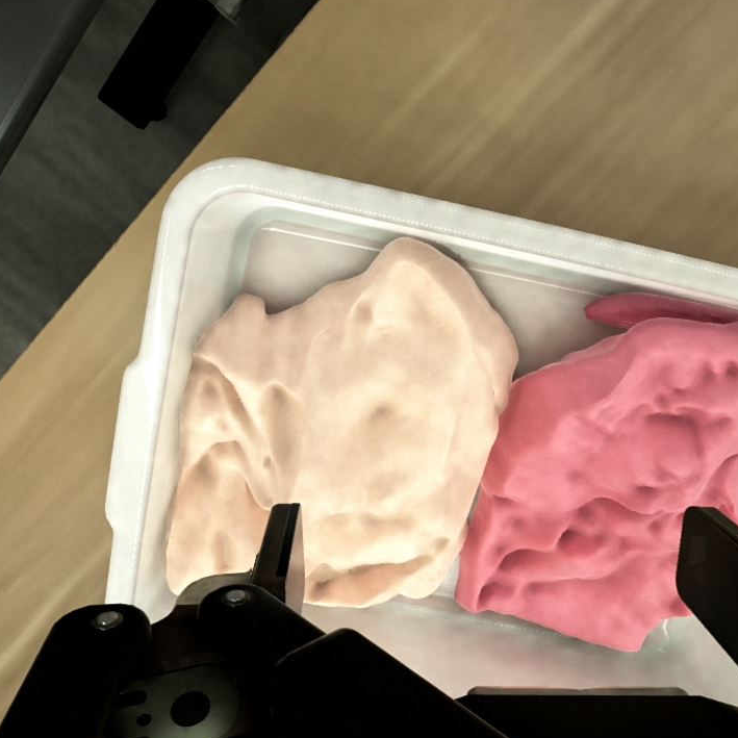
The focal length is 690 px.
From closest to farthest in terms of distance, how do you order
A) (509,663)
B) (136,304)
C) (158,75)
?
(136,304) < (509,663) < (158,75)

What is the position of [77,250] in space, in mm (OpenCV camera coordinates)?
(-458, -186, 1077)

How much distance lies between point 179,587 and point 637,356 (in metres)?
0.25

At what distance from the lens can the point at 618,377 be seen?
0.32m

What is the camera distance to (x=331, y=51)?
1.173 feet

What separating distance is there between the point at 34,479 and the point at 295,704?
37.6 cm

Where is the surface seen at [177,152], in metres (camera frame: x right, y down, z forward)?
(-0.291, -0.329, 1.042)

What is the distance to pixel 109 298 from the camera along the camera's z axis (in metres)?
0.39

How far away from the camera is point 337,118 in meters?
0.37

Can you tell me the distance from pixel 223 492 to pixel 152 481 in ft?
0.18

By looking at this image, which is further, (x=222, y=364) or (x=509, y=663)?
(x=509, y=663)

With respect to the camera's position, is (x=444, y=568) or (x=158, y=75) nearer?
(x=444, y=568)

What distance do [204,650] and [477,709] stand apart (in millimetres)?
42

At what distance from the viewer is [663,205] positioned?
38.2cm

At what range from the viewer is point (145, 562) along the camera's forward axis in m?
0.33

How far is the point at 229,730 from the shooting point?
10.8cm

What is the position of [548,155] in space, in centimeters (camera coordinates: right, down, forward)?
(9.7, -11.5, 37.4)

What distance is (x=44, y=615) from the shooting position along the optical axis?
433 millimetres

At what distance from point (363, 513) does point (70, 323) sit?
0.20 m

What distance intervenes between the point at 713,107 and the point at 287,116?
227 millimetres

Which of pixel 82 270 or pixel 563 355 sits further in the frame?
pixel 82 270

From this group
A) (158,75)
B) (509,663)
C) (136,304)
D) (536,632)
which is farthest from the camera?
(158,75)

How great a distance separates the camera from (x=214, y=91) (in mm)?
1021
